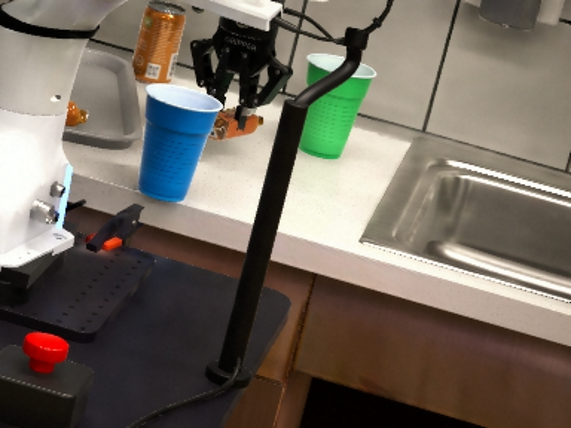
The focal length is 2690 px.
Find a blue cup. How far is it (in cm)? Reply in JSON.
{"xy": [176, 122], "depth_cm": 309.0}
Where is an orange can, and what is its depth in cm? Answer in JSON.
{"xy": [164, 39], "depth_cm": 358.9}
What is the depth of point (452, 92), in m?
3.681
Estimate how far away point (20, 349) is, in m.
2.545
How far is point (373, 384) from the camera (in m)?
3.181
